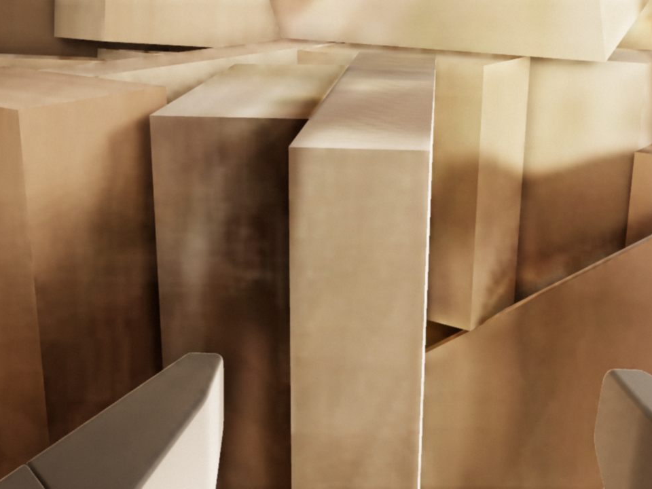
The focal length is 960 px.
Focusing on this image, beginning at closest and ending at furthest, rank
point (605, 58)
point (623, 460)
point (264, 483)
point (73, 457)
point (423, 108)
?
point (73, 457)
point (623, 460)
point (423, 108)
point (264, 483)
point (605, 58)

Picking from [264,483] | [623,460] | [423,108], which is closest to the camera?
[623,460]

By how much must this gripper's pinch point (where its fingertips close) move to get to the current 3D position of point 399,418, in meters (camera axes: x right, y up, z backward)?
(-0.001, -0.002, -0.003)

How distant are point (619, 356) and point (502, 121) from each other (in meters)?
0.055

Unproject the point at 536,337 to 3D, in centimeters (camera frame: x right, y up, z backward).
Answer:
(4.5, -2.0, -20.5)

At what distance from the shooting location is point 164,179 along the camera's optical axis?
0.487 ft

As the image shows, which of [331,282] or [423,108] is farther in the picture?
[423,108]

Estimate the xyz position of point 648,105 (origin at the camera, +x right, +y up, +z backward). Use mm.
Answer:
(68, 29, -205)

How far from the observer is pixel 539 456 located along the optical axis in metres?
0.212

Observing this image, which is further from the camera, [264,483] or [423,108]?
[264,483]

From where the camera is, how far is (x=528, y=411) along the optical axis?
211mm

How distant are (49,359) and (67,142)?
0.033 metres

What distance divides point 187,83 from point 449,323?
0.255 feet

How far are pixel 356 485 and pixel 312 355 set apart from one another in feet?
0.060

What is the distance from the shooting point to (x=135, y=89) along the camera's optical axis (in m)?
0.150

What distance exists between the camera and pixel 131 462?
81 mm

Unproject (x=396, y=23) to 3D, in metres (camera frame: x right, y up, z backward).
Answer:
(0.016, 0.050, -0.217)

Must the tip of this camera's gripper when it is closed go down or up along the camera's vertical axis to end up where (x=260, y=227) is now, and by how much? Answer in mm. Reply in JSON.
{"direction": "up", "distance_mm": 22}

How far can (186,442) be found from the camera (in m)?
0.091

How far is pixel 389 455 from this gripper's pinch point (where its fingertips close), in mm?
9

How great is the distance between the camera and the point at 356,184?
0.361 ft

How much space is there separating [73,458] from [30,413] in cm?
7.2

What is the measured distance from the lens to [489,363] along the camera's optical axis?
0.702 feet

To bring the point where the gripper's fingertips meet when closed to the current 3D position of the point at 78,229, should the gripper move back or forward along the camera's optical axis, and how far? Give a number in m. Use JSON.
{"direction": "forward", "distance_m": 0.029}

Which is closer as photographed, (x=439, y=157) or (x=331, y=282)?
(x=331, y=282)

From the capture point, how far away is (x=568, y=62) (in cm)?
20.8
